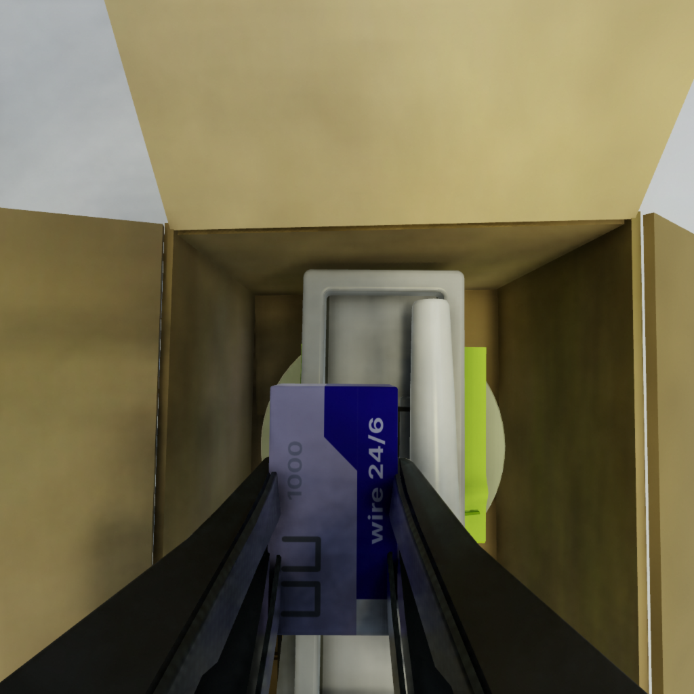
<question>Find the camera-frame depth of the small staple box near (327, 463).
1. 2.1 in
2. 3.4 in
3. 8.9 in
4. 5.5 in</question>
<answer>2</answer>
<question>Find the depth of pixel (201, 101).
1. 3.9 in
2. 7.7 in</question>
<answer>1</answer>
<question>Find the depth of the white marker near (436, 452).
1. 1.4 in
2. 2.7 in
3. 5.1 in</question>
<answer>3</answer>
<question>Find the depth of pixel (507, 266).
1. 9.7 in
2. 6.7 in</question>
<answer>2</answer>
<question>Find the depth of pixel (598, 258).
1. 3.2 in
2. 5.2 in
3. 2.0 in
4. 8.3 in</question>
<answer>2</answer>
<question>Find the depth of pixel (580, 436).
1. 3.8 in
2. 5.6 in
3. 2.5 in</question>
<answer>2</answer>
